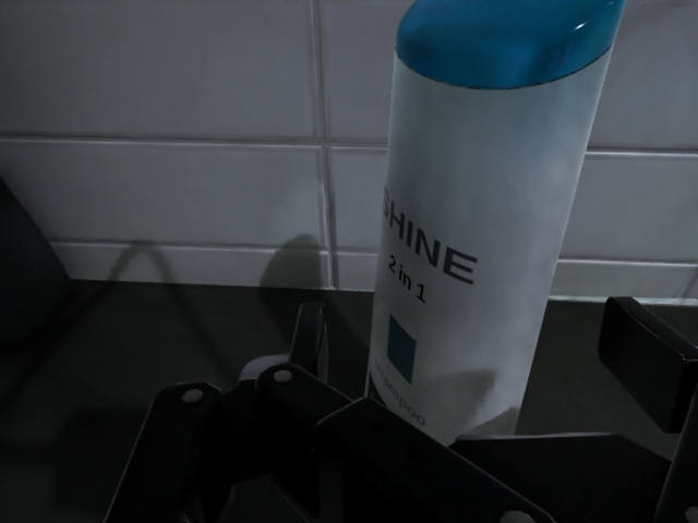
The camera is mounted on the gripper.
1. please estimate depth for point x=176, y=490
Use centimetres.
8.0 centimetres
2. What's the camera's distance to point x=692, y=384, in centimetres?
11.7 centimetres
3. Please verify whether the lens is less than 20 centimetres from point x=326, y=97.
no
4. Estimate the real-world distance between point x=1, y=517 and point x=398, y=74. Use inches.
10.2 inches
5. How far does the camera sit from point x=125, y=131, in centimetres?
27.1 centimetres
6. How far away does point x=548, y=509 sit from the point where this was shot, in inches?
3.0 inches
